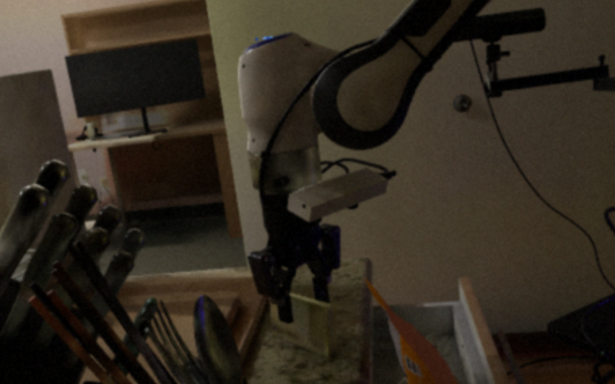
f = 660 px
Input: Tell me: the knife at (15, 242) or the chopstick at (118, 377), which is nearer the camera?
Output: the chopstick
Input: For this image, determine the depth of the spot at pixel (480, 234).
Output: 234 cm
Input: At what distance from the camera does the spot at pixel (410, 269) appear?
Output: 239 cm
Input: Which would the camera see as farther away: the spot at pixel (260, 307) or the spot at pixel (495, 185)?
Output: the spot at pixel (495, 185)
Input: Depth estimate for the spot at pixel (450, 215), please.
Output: 233 cm
